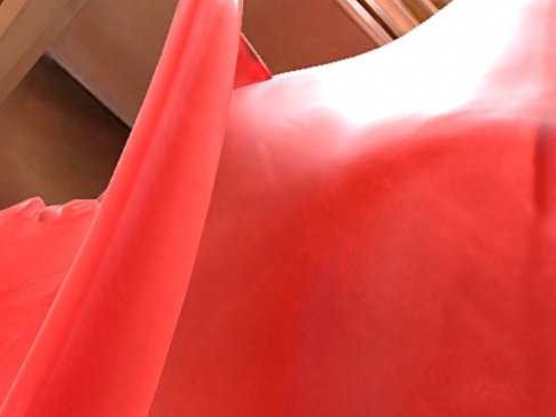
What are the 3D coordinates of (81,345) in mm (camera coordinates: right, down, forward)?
(-19, 13, 64)

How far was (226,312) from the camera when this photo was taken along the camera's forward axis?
17.2 cm

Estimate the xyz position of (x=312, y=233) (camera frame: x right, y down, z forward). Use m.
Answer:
(0.009, 0.006, 0.160)

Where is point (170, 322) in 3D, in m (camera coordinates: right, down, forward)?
(-0.015, 0.015, 0.091)

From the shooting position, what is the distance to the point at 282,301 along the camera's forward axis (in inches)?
6.21

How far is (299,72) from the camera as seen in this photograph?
27.8cm

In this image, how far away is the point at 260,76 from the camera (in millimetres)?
283

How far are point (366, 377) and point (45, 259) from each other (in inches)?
5.98

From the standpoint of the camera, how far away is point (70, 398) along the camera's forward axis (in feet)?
0.206

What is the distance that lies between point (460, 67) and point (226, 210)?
87 millimetres

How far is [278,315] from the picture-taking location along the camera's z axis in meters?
0.157

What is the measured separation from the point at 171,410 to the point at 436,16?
0.642 ft

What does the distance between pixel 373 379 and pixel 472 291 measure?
0.029 metres

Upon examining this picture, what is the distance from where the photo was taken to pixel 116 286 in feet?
0.229

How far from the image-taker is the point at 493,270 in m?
0.142

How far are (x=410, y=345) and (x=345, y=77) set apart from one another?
0.138 metres

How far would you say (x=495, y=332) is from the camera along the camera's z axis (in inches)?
5.44

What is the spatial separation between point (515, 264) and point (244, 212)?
0.264 feet
